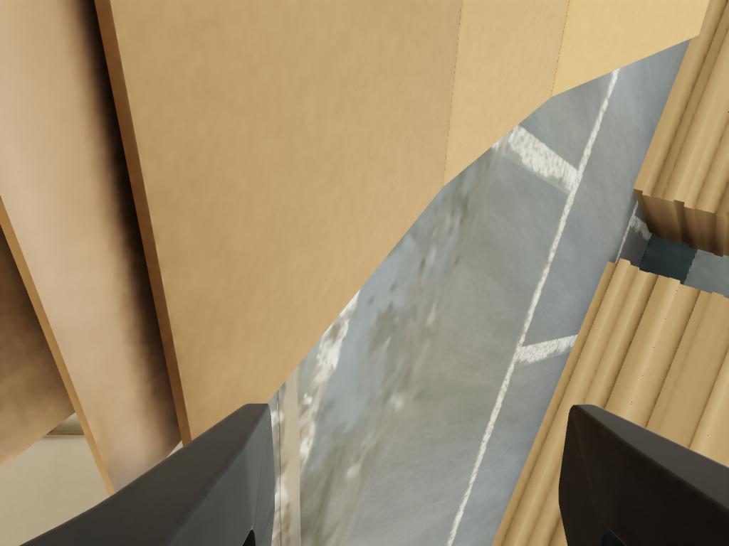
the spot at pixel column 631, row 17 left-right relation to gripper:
Right
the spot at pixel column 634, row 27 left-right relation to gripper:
Right
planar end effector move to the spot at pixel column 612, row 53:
Right 0.075 meters, up 0.027 meters
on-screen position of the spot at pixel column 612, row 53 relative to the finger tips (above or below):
Above
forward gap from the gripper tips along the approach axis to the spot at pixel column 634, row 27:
0.177 meters
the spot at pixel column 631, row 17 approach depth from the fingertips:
0.174 meters
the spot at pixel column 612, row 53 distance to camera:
0.231 meters
